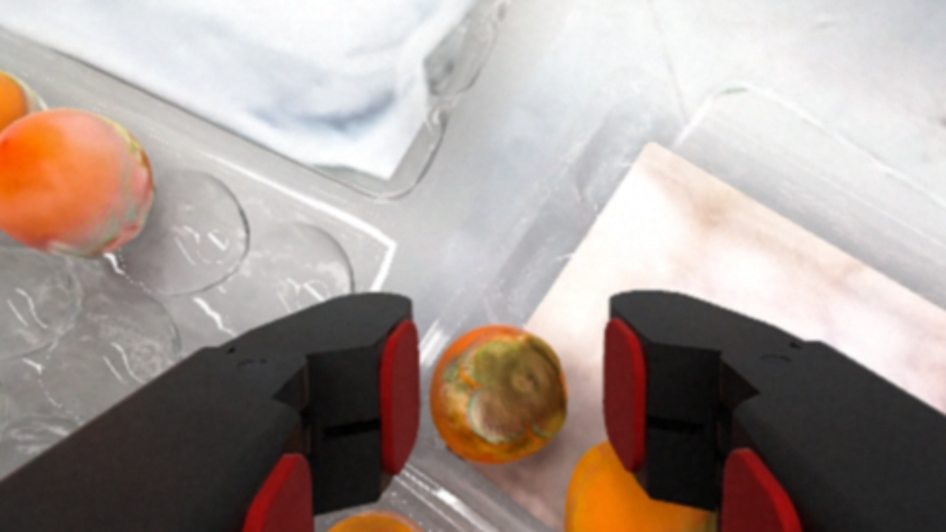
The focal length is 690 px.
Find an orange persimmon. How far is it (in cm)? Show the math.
Pixel: (492, 394)
Opposite edges: (429, 394), (567, 394)
Span in pixels = 567 - 429 = 138 px
Actual span ≈ 4.0 cm
Distance from the camera = focal length * actual span / span in pixels = 690 * 4.0 / 138 = 20.0 cm
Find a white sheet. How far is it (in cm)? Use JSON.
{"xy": [311, 49], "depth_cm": 26.6}
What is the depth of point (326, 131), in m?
0.244
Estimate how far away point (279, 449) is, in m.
0.108
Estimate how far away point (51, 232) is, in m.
0.219
